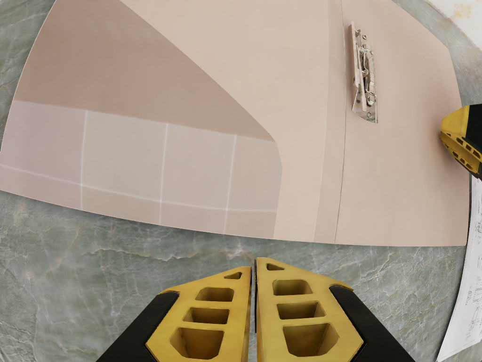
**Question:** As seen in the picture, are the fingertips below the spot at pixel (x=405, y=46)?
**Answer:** yes

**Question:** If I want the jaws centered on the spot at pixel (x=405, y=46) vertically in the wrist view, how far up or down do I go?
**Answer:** 12.3 cm up

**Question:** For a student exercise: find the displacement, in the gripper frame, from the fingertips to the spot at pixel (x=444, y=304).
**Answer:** 25.0 cm right, then 16.0 cm down, then 6.7 cm forward

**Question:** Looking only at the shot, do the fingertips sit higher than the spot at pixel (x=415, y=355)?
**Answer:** yes

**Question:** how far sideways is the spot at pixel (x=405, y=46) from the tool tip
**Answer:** 18.5 cm right

